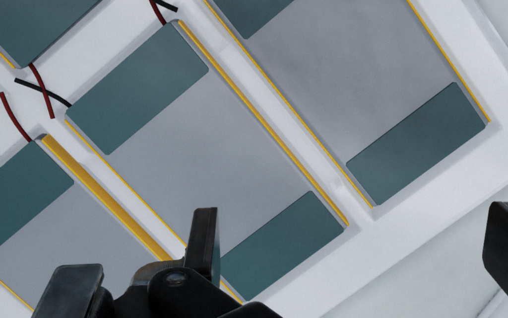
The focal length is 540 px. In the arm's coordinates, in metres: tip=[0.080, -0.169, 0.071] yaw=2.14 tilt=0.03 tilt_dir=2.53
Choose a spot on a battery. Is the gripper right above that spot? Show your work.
Battery: at (168, 98)
Spot straight below the gripper: (312, 150)
Error right in the picture ≈ -0.062 m
Error up in the picture ≈ 0.026 m
Picture right, in the arm's axes = (cos(yaw), sin(yaw)) = (cos(2.14), sin(2.14)) = (-0.539, 0.842)
Picture up, in the arm's axes = (-sin(yaw), cos(yaw)) = (-0.842, -0.539)
Move = error right × picture right + error up × picture up = -0.062 × (-0.539, 0.842) + 0.026 × (-0.842, -0.539) = (0.012, -0.066) m
Goal = tip + move = (0.080, -0.169) + (0.012, -0.066) = (0.092, -0.235) m
Length of the move = √(0.012² + (-0.066)²) = 0.067 m
Lined up (within 0.02 m)? 0.067 ≥ 0.02, so no
